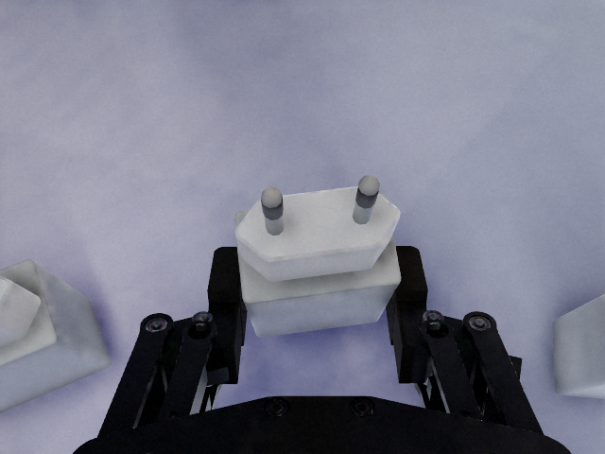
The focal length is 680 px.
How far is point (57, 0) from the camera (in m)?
0.25
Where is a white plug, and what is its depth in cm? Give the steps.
Location: (324, 271)
Edge pixels: (239, 265), (394, 246)
Size in the image = √((394 − 239)² + (265 − 246)²) = 156 px
Actual size ≈ 3.7 cm
Depth = focal length × actual size ÷ size in the image = 680 × 3.7 ÷ 156 = 16.1 cm
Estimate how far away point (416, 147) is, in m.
0.23
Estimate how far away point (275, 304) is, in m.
0.16
